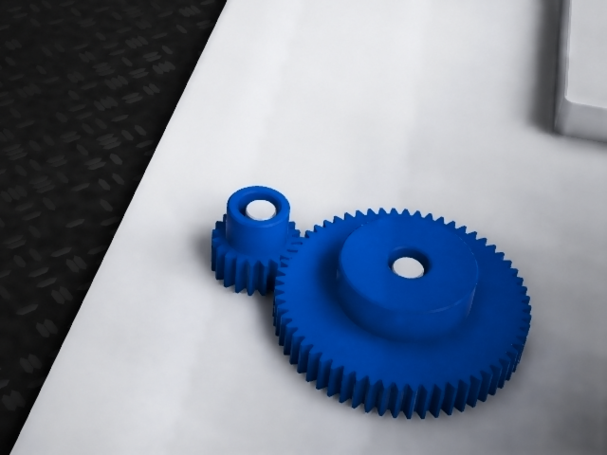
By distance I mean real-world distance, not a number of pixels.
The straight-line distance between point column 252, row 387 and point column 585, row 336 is 8.5 centimetres.
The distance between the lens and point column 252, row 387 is 27.5 centimetres.
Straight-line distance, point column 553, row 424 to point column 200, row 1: 20.7 centimetres.
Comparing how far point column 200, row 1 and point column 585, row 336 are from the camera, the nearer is point column 585, row 336.
